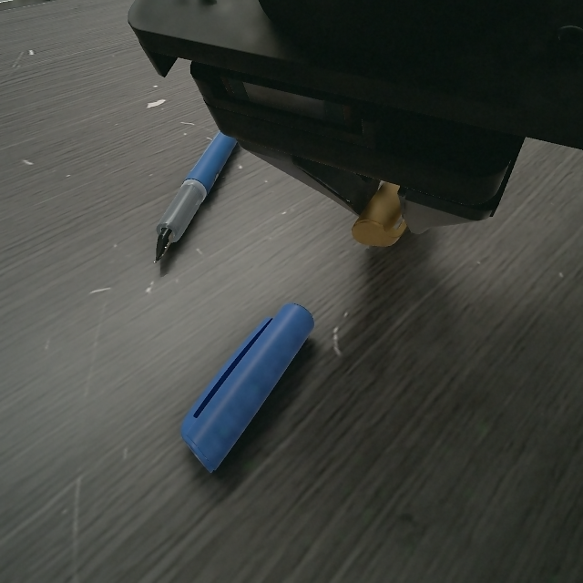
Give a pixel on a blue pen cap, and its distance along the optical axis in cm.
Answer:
[238, 388], 12.5 cm

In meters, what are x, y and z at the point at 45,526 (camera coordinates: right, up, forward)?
(-0.063, -0.060, 0.112)

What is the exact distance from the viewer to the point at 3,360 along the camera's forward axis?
0.467 ft

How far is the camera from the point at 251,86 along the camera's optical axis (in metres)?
0.092

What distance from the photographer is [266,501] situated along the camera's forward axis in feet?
0.388

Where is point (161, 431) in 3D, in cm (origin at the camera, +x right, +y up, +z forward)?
(-3.8, -4.1, 12.9)

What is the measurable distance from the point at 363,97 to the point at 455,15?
0.018 metres

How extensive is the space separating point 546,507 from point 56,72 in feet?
1.101

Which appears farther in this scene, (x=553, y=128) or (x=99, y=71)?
(x=99, y=71)

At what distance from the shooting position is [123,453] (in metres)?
0.125

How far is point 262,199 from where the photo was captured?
20.4cm

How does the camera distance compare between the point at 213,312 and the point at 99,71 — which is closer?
the point at 213,312

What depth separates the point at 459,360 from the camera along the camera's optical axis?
15.1 centimetres

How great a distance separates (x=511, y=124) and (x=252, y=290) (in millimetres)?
112

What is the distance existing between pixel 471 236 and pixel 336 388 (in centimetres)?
10.1

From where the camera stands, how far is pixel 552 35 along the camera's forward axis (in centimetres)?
6.8

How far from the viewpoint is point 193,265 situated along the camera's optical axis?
174mm

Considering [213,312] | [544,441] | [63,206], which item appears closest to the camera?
[544,441]
